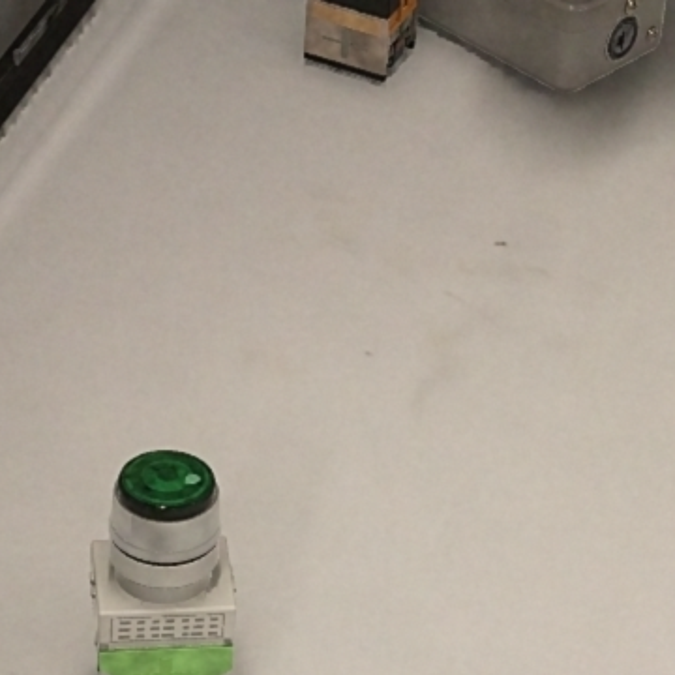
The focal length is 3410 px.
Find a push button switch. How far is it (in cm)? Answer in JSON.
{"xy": [177, 548], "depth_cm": 84.5}
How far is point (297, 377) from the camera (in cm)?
101.7
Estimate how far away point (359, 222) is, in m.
1.083
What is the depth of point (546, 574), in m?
0.960
